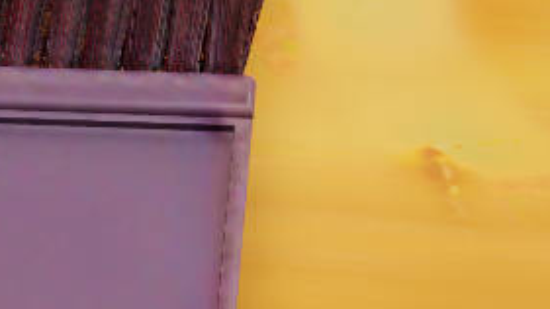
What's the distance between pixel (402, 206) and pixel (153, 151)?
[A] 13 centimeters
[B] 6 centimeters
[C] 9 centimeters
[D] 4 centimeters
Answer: D
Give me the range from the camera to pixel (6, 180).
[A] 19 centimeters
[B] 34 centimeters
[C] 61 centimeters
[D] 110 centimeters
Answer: A
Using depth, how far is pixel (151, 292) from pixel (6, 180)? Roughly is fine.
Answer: 3 centimeters
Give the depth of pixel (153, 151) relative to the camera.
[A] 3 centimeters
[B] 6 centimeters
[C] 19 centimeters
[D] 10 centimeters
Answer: C
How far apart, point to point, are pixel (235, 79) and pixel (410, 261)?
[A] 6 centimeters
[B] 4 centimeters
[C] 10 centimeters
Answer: B
